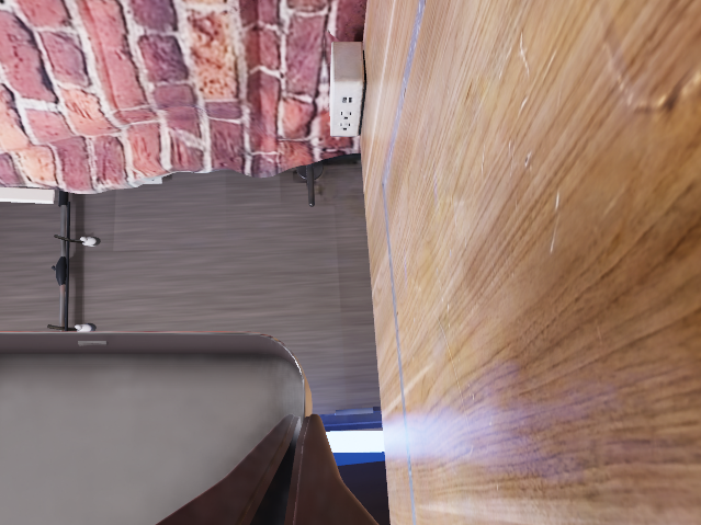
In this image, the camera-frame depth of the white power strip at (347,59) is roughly 85.8 cm.
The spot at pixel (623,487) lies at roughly 19.0 cm from the camera.
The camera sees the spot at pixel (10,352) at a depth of 14.1 cm.
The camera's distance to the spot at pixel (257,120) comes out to 106.4 cm.
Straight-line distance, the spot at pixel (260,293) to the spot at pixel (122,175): 93.5 cm.
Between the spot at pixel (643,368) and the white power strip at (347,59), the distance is 75.6 cm.
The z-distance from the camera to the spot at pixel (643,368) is 17.5 cm.
